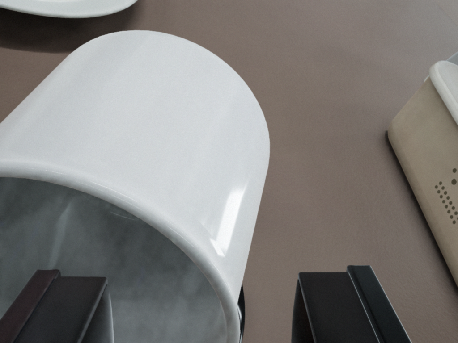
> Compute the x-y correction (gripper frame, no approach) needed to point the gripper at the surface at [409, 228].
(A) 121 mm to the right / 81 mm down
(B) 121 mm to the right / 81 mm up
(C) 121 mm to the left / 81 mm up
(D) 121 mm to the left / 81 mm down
A
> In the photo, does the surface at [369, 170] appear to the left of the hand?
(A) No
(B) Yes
A
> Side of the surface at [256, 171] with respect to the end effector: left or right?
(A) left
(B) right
B
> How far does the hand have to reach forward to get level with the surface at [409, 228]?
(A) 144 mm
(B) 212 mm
B
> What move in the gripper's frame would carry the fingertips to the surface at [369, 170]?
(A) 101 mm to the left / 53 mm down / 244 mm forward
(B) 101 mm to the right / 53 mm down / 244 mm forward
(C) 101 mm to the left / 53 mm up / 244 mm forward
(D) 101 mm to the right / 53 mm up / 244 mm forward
B
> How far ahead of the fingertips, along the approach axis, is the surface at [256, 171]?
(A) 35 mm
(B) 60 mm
B
